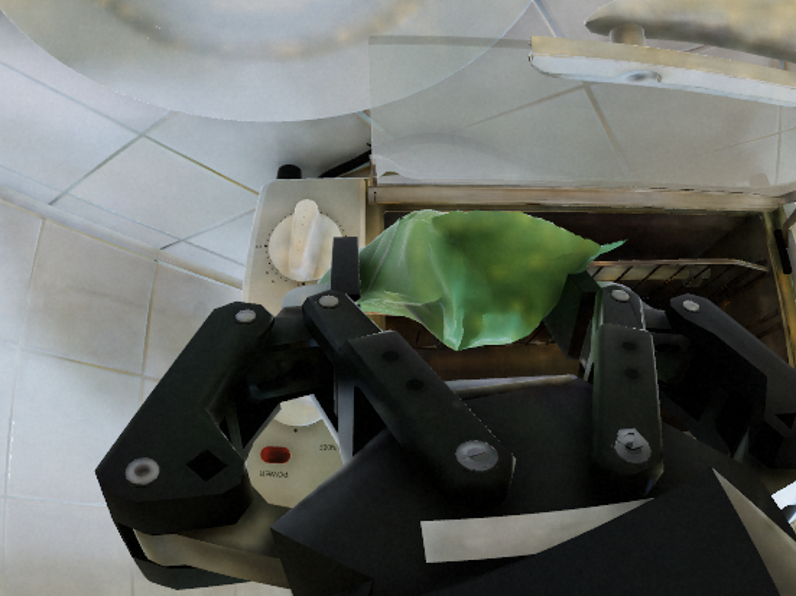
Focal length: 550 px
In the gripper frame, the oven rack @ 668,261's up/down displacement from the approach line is 5.1 cm down.
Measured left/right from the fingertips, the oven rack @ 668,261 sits 15.9 cm to the right.
